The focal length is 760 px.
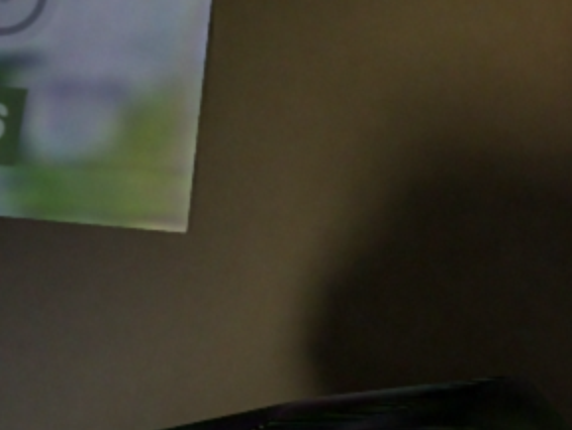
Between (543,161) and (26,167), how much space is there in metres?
0.10

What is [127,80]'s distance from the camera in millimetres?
143

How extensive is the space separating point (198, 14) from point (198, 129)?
0.02 m

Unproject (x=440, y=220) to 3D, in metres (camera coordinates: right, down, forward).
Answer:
(0.029, 0.001, 0.140)

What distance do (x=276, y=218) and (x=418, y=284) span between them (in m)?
0.03

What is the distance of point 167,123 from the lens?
142mm

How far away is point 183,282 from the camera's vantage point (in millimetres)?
141

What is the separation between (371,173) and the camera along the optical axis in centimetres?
14.1

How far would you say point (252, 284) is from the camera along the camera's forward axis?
14.1 centimetres

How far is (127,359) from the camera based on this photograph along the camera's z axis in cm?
14.1

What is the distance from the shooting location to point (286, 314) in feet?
0.46

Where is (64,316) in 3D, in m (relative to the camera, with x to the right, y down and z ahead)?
(-0.040, 0.018, 0.142)

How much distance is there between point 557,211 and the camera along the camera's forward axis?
0.14 meters

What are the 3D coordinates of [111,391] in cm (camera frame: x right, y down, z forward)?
(-3.1, 3.2, 14.0)

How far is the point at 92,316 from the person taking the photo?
0.464 feet
